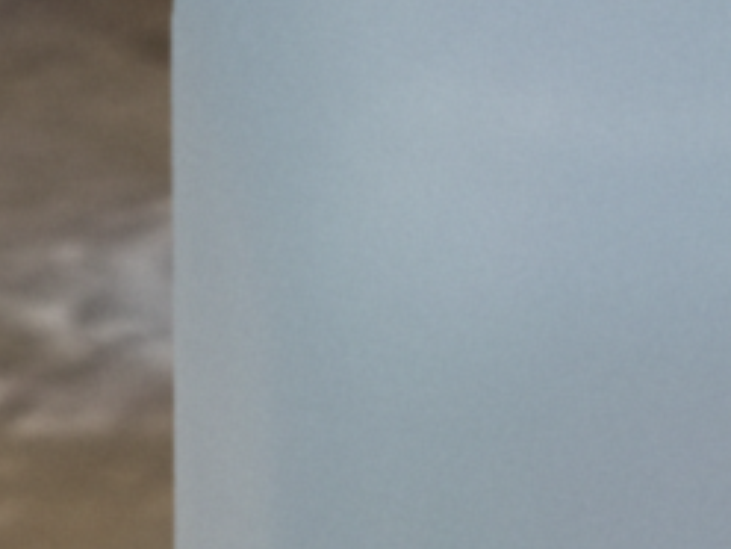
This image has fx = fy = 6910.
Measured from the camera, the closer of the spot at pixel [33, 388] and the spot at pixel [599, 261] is the spot at pixel [599, 261].
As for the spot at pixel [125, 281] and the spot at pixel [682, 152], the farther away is the spot at pixel [125, 281].
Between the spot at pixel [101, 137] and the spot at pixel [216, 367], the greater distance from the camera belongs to the spot at pixel [101, 137].
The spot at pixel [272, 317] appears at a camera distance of 0.389m.
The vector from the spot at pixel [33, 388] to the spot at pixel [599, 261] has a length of 0.304m.
